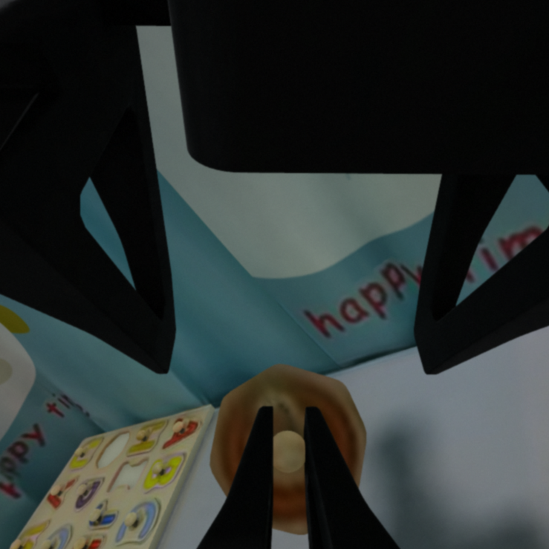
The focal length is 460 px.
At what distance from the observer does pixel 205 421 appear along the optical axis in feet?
1.31

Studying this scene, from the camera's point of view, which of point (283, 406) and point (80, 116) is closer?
point (80, 116)

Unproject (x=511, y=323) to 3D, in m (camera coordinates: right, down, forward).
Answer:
(0.041, 0.009, 0.080)

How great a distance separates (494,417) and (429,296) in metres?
0.16

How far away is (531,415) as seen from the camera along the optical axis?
0.23 meters

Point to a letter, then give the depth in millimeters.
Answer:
(186, 423), 413 millimeters

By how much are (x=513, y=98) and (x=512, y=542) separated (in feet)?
0.69

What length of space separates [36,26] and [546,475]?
24.0 centimetres

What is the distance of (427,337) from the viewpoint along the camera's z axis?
0.376ft

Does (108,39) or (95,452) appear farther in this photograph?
(95,452)

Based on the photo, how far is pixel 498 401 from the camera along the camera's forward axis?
24.5 cm

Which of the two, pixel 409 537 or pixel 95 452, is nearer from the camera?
pixel 409 537

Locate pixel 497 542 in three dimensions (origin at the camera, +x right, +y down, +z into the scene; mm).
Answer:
(94, 113, 193)

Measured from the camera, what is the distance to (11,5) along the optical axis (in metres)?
0.07

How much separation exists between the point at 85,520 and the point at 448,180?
0.42 m

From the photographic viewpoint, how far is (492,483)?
21.3 cm

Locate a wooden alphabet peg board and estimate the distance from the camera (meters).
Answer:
(125,469), 0.423 meters

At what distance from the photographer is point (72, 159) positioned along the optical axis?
66 millimetres

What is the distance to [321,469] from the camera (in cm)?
9.1
